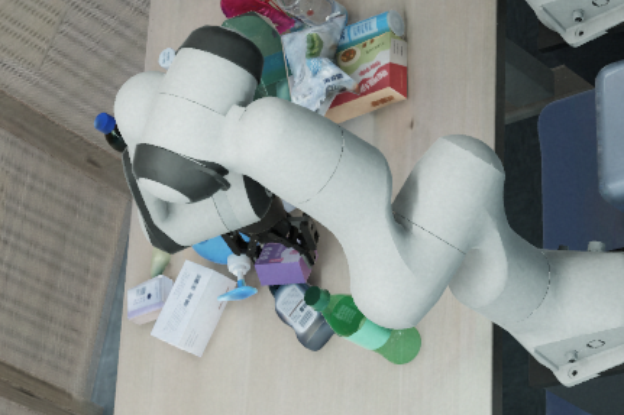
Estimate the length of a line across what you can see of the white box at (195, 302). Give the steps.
Physical size ~ 12.7 cm
Edge pixels: (175, 346), (212, 269)
Size in pixels = sqrt((212 - 175)**2 + (346 - 269)**2) = 85 px
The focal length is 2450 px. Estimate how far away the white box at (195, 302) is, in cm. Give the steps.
Depth = focal length * physical size / size in pixels = 2450 * 12.7 / 85 = 366.1 cm
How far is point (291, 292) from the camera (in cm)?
354.4
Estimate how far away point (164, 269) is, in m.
3.78
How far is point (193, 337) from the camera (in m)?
3.65
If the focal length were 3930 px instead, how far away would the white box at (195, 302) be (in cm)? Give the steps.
Depth = focal length * physical size / size in pixels = 3930 * 12.7 / 85 = 587.2 cm
